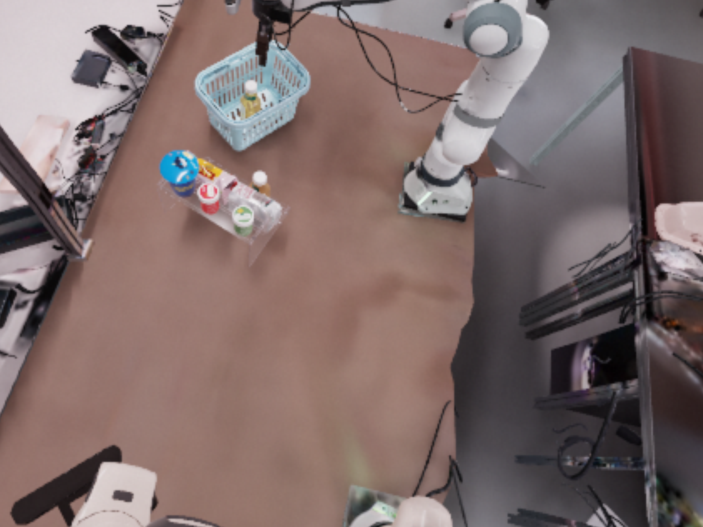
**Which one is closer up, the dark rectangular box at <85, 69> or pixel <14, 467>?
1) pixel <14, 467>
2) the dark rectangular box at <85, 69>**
1)

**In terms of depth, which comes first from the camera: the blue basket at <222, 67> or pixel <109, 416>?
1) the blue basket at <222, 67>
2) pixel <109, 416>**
2)

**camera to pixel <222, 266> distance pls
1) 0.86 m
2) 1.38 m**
2)

